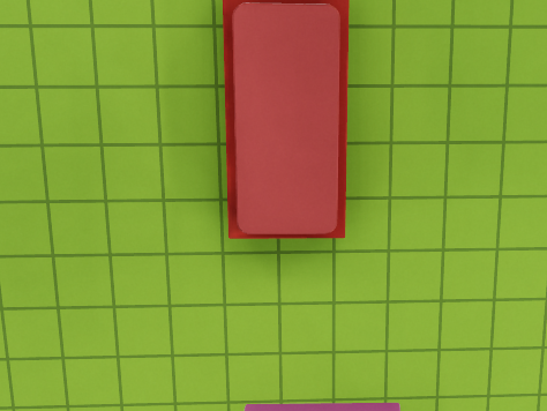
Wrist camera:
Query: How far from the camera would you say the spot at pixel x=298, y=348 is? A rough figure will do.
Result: ~27 cm.
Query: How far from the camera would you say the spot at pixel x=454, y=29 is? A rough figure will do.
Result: ~25 cm.
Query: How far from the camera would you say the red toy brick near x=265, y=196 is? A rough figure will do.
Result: ~24 cm.
